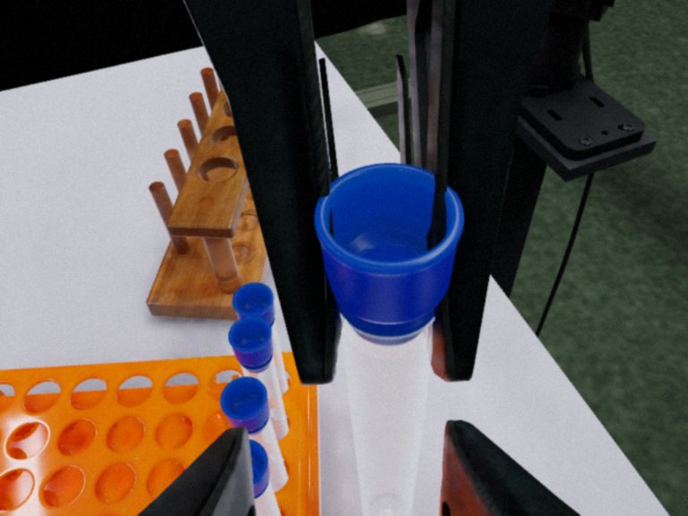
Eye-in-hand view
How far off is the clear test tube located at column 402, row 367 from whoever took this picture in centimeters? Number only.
7.6
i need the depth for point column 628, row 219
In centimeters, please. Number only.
117.9
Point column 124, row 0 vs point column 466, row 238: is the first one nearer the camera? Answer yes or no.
no
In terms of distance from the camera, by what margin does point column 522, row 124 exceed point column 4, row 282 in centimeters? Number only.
7.8
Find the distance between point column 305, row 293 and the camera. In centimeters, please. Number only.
6.8
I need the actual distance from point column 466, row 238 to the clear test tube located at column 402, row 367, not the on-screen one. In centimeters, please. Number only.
2.0
